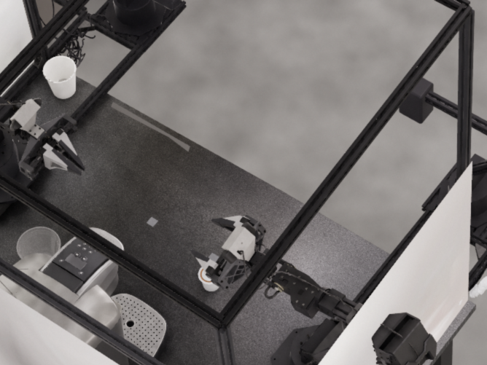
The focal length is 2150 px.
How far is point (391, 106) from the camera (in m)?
3.643
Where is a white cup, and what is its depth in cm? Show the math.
Pixel: (63, 68)
Opposite edges: (59, 56), (59, 98)
Apparent size = 98 - 56 = 42 px
Physical size ≈ 9.9 cm
Distance = focal length · physical size / apparent size = 2150 · 9.9 / 42 = 506.8 cm
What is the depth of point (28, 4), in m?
4.844
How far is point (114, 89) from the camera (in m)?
5.910
